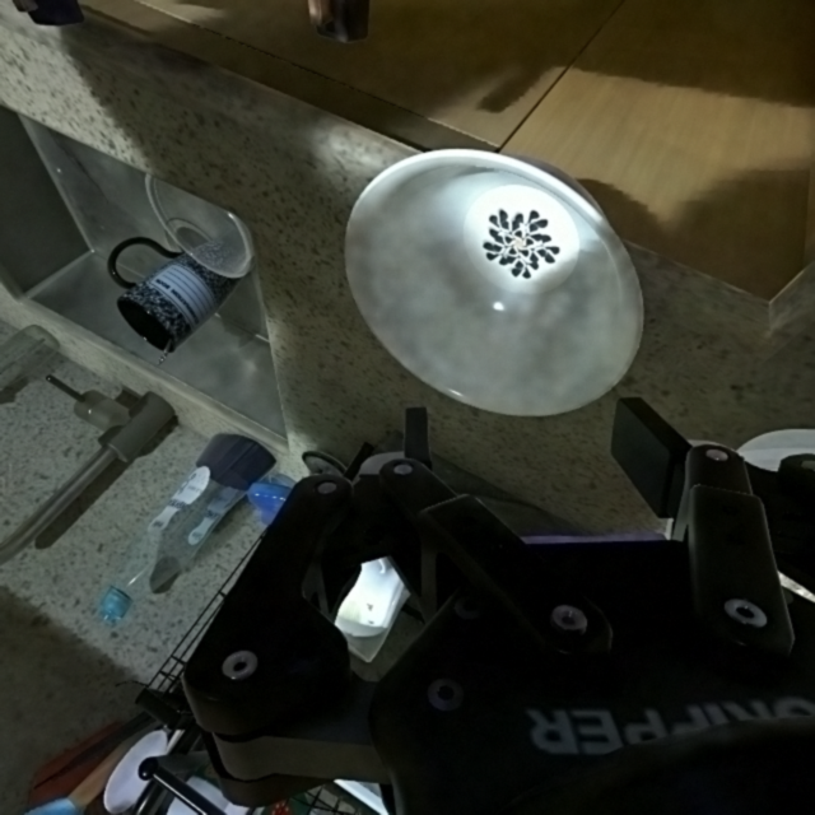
1. Tell me the sideways offset of the spot at (311, 318) relative to the end effector. Round it.
12 centimeters to the left.
2. Next target the spot at (220, 166): what gripper-frame move gets the fingertips there? Round it.
17 centimeters to the left; 9 centimeters up; 23 centimeters forward.
3. Hey, is the white bowl at (496, 236) within 7 centimeters of your fingertips right now?
No.
